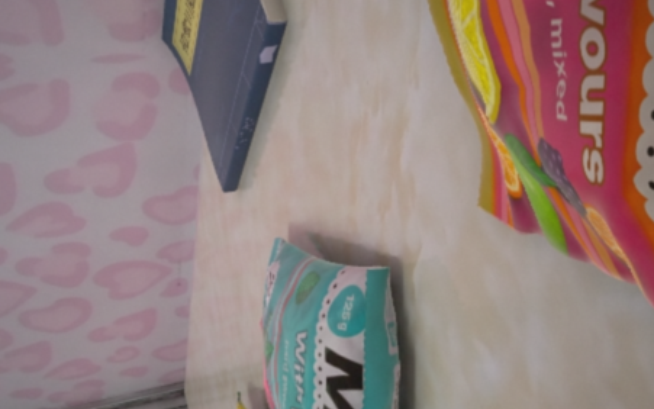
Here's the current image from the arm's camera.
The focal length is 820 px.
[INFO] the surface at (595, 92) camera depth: 12.6 centimetres
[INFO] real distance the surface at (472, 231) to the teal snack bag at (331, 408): 10.5 centimetres
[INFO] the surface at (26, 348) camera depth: 88.7 centimetres
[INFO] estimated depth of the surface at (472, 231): 24.9 centimetres
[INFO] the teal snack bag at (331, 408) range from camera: 31.3 centimetres
